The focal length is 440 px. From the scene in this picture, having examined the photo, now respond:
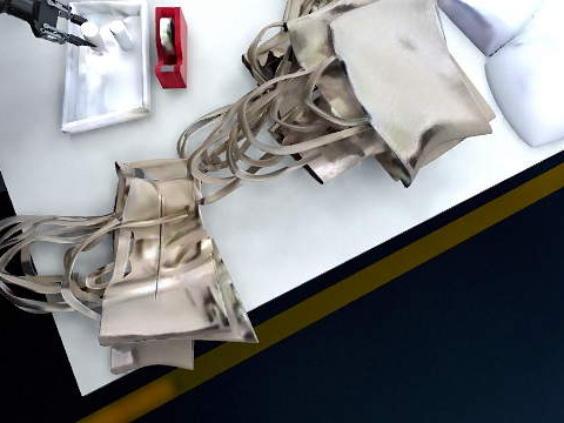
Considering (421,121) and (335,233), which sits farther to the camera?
(335,233)

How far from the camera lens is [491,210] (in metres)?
1.858

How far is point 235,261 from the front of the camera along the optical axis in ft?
3.453

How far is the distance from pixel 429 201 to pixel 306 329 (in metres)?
0.864

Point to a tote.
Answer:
(308,46)

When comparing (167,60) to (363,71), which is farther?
(167,60)

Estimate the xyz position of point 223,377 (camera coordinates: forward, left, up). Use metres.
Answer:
(1.702, 0.217, -0.628)

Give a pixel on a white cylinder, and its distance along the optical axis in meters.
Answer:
[92, 32], 1.018 meters

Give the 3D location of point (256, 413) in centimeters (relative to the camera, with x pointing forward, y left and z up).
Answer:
(166.8, 9.2, -75.0)

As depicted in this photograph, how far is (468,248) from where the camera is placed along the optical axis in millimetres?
1818

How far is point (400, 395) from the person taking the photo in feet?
5.489

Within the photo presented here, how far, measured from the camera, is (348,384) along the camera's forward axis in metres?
1.687

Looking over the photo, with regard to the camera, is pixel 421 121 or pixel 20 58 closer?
pixel 421 121

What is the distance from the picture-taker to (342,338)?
1731 millimetres

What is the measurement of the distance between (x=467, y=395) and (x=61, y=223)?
1523 mm

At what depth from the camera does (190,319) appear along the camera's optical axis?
91.1cm

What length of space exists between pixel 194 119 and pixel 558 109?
0.925 meters

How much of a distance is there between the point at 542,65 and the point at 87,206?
1.184 metres

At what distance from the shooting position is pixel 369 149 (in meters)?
0.996
